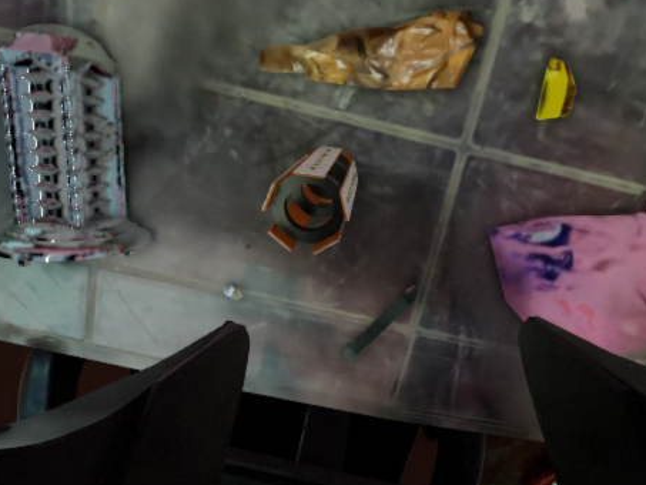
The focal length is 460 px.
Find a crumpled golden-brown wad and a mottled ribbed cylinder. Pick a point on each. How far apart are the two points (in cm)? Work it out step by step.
Crumpled golden-brown wad: at (447, 34), depth ≈ 27.6 cm
Mottled ribbed cylinder: at (83, 63), depth ≈ 27.2 cm
Difference in the image plane ≈ 21.5 cm
Depth difference = 27.6 - 27.2 = 0.4 cm
Total distance = √(difference in the image plane² + depth difference²) = √(21.5² + 0.4²) = 21.5 cm
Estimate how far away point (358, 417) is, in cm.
74.5
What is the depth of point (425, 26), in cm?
27.7
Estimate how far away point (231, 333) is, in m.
0.132
